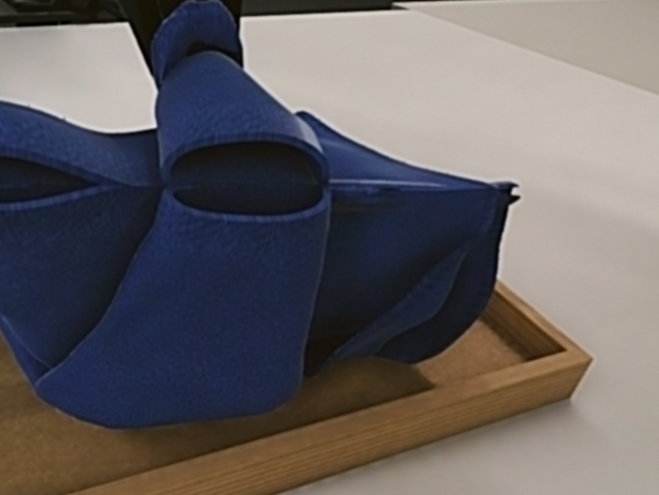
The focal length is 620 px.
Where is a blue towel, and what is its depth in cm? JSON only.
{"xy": [209, 286], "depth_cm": 16.5}
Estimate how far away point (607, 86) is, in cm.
73.3
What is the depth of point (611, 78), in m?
0.77
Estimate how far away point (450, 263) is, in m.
0.22
